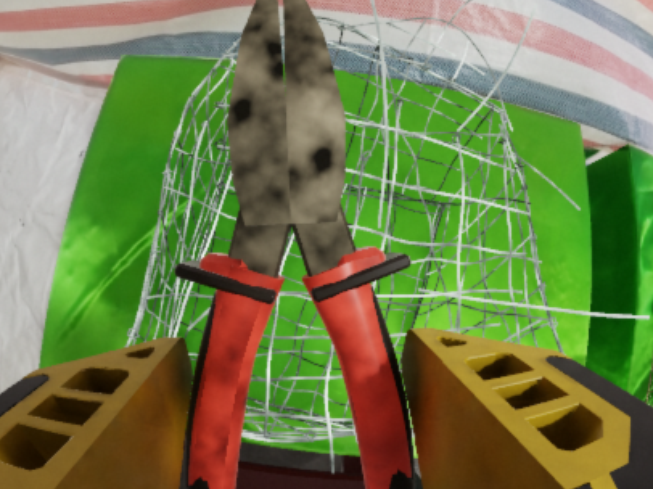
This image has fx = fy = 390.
Figure out whether the spot at pixel <237, 161> lies left or right of the hand.
1) left
2) right
1
2 cm forward along the gripper axis — would that still leave it short of the spot at pixel <327, 214>?
1) No
2) Yes
1
Where is the spot at pixel <327, 214> left-right relative to the gripper fingers, and how far?
right: 0.6 cm
In this picture, how far from the camera is the spot at pixel <291, 357>?
1) 21.9 cm
2) 13.2 cm
3) 36.3 cm
3
